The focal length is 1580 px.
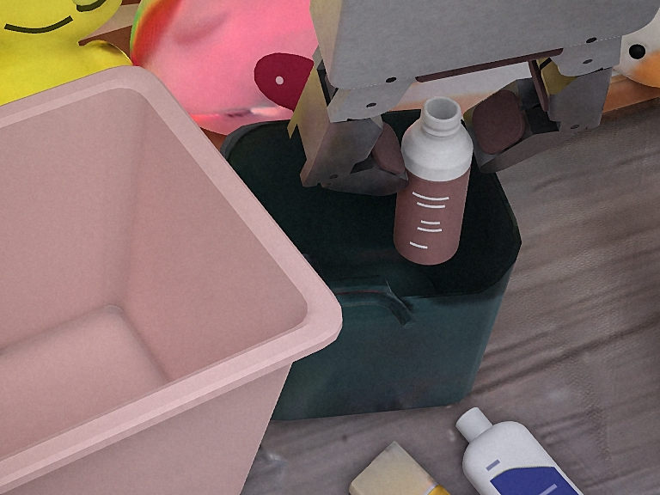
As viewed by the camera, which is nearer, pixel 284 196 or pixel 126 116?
pixel 126 116

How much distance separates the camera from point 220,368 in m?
0.763

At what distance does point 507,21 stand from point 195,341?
1.067 feet

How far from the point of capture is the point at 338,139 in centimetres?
76.7

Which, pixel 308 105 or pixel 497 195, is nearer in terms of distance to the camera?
pixel 308 105

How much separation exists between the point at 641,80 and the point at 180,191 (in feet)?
1.289

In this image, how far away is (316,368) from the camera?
0.931 metres

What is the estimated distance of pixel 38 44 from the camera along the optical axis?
37.68 inches

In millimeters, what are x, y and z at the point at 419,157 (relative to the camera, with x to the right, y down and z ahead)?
(48, -48, 844)

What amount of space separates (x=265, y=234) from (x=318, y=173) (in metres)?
0.046

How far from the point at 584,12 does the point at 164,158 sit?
0.920 ft

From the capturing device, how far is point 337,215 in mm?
1011

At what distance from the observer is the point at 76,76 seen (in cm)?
96.0

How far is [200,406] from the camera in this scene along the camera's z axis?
2.612 feet

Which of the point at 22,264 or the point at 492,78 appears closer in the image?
the point at 22,264

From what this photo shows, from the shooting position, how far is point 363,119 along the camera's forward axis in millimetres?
752

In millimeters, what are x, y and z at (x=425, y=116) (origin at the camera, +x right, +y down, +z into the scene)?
(51, -69, 835)
